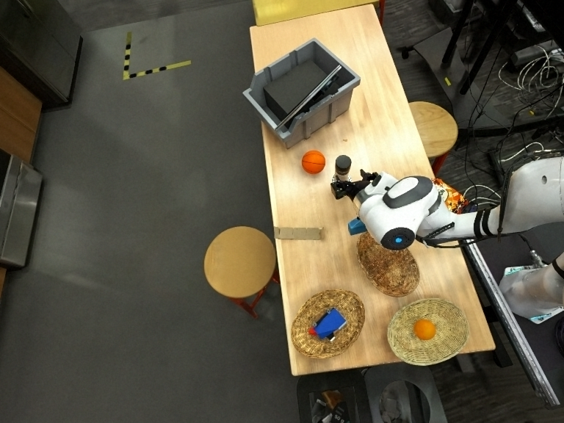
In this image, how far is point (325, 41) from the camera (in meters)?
1.459

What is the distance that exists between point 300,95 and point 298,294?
72.4cm

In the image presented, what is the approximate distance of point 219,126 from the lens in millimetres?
2617

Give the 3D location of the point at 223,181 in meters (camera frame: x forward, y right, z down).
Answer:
(2.410, -0.438, -0.228)

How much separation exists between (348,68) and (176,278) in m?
1.674

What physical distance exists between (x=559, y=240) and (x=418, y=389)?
2.831ft

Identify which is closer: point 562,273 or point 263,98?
point 562,273

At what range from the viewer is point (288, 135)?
1.144m

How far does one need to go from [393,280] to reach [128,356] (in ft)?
5.764

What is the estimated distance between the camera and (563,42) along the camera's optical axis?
1492 millimetres

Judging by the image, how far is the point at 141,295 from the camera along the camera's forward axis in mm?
2130

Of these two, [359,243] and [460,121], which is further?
[460,121]

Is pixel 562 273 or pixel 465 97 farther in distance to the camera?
pixel 465 97

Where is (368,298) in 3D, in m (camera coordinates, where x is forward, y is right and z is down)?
(1.013, 0.272, 0.274)

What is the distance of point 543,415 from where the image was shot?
1651mm

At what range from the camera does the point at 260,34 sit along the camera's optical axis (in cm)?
152.2

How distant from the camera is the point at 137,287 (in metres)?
2.155

